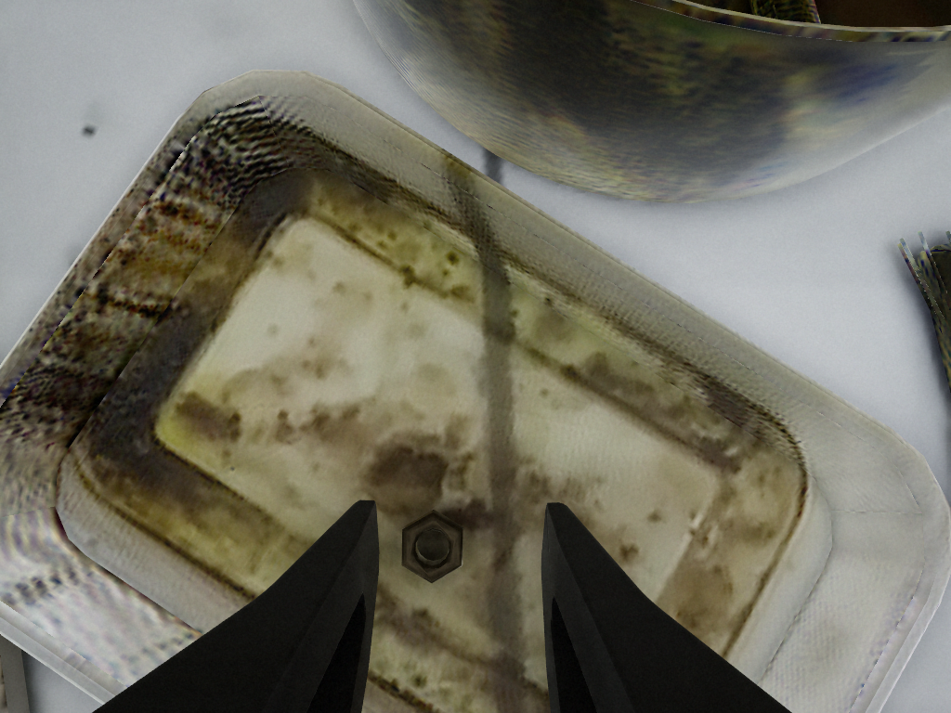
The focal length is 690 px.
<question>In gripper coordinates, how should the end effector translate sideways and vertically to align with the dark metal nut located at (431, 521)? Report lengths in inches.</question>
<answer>Left: 0.3 inches, then down: 0.8 inches.</answer>
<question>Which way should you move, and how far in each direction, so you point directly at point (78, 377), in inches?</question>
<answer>Left: 3.2 inches, then up: 0.3 inches.</answer>
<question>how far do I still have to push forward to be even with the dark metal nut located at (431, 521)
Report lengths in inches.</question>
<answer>0.9 inches.</answer>
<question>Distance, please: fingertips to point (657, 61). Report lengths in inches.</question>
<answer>3.0 inches.</answer>
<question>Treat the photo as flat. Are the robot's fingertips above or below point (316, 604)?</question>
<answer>Above.</answer>
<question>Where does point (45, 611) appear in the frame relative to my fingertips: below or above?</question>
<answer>Below.</answer>
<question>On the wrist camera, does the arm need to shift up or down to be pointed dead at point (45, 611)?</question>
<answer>Down.</answer>
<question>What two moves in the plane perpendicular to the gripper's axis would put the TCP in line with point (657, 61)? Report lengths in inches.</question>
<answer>Right: 1.1 inches, then up: 2.8 inches.</answer>
